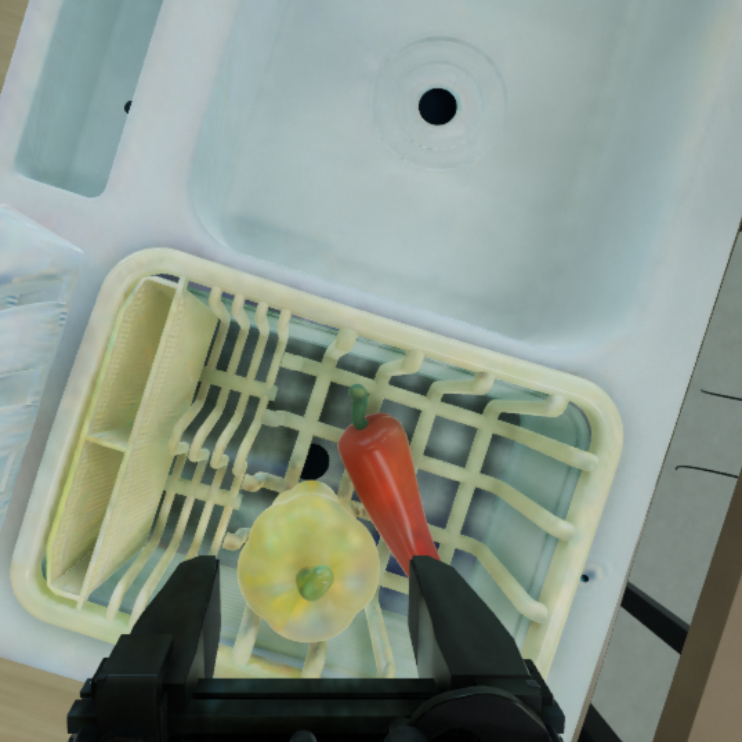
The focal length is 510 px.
The span of the yellow bell pepper seen at (x=306, y=527) from edge to edge is 4 cm.
The Euclidean distance from the yellow dish rack seen at (x=137, y=391) to the yellow bell pepper seen at (x=306, y=527) measures 8 cm.
Of the yellow dish rack and the yellow bell pepper seen at (x=306, y=527), the one nearer the lens is the yellow bell pepper.
